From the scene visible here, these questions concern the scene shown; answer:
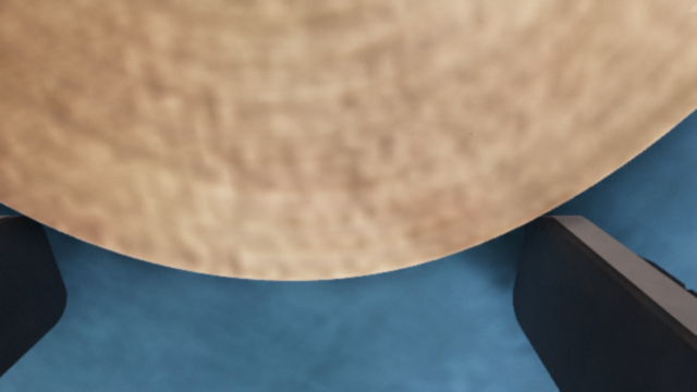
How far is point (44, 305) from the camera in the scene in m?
0.06

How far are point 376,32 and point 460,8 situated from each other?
11 mm

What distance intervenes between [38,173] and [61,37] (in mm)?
21

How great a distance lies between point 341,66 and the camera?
4.8 centimetres

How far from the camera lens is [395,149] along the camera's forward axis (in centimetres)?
5.2

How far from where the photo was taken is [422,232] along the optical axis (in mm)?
57

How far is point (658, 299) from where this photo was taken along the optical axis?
3.9cm

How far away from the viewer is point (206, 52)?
0.05 metres

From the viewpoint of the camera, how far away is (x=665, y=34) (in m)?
0.05

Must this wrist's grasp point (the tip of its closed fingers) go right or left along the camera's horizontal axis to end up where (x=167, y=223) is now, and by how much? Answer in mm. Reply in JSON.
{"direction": "left", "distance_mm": 18}

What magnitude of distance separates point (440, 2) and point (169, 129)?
40 millimetres

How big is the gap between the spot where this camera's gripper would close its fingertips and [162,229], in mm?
23

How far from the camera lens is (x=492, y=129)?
0.05 meters

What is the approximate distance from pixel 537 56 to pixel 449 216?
25mm

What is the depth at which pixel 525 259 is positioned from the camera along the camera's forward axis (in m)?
0.06

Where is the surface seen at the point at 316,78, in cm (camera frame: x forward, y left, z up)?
(4.8, 0.4, 1.6)

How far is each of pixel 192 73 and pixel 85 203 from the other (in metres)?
0.03

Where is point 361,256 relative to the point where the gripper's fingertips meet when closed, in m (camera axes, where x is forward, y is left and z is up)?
(-0.012, -0.013, 0.000)

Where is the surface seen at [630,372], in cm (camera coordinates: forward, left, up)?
(4.0, -3.1, -2.0)

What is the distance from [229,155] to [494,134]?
0.04 m

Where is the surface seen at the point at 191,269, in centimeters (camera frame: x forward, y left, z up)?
(6.1, 2.7, -1.2)
